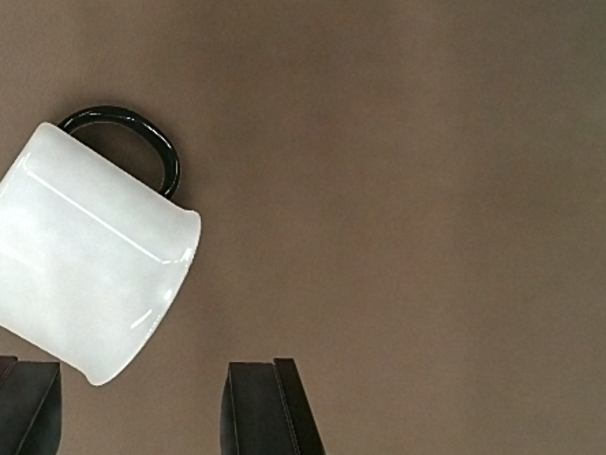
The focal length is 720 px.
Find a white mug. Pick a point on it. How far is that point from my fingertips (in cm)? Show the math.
Where the fingertips would meet: at (145, 394), depth ~ 16.9 cm
White mug: at (59, 257), depth ~ 28.7 cm
Forward = object depth - fingertip depth = 28.7 - 16.9 = 11.8 cm
Right of the fingertips ~ -4.4 cm
Down from the fingertips ~ -1.5 cm
Total distance = sqrt(forward**2 + right**2 + down**2) = sqrt(11.8**2 + (-4.4)**2 + (-1.5)**2) = 12.7 cm
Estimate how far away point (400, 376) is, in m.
0.424
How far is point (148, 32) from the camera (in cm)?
36.4
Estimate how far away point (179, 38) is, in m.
0.367
